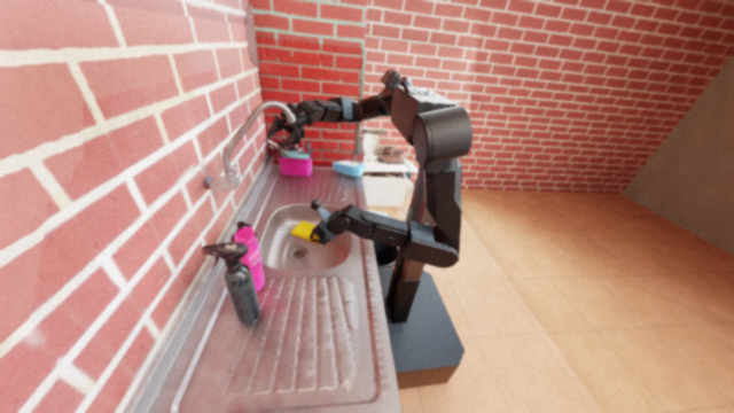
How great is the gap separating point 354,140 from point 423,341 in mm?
1150

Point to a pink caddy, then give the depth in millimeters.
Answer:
[287,170], 1310 millimeters

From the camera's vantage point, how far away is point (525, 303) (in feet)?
5.883

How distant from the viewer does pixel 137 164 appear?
45.6cm

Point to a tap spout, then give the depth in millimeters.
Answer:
[237,138], 652 millimeters

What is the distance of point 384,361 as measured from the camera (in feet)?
1.953

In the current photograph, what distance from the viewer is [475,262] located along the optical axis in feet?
6.837

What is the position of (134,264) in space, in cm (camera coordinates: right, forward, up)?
(-44.0, 45.8, -11.0)

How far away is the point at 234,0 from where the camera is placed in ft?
2.911

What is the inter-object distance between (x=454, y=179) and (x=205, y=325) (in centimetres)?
73.9

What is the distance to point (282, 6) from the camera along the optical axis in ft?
3.440

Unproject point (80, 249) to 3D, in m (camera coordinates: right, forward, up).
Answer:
(-0.424, 0.358, -0.064)

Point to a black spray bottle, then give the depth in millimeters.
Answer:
(236,283), 550 millimeters

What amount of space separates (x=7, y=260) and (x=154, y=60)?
0.420 metres

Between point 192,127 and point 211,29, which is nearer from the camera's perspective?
point 192,127

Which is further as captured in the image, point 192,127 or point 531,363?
point 531,363

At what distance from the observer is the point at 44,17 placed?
0.305m

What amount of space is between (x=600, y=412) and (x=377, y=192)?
6.802ft

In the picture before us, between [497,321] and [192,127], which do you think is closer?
[192,127]

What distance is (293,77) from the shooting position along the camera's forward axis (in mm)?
1201
